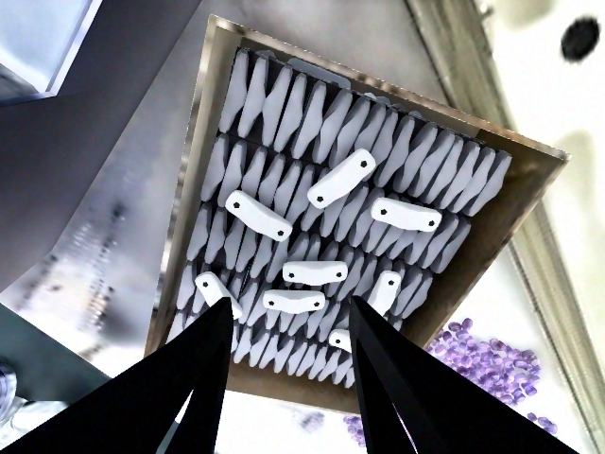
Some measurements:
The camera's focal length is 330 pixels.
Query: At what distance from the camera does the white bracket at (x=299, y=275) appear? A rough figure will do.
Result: I'd say 14 cm.
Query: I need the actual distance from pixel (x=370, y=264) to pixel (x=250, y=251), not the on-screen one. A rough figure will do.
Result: Somewhere around 5 cm.
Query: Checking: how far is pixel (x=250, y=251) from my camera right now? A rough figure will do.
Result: Estimated at 14 cm.
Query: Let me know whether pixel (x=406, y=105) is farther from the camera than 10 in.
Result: nope
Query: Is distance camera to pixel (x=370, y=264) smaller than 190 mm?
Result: yep
